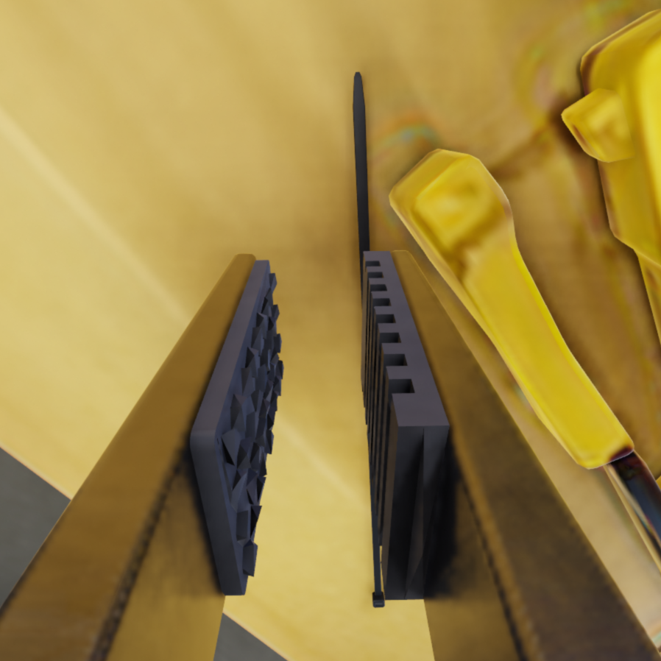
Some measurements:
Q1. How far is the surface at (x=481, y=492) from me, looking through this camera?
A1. about 30 mm

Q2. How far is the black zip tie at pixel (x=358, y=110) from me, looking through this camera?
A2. about 99 mm

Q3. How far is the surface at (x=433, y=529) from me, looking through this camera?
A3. about 40 mm

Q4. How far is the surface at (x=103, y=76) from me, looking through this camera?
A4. about 99 mm

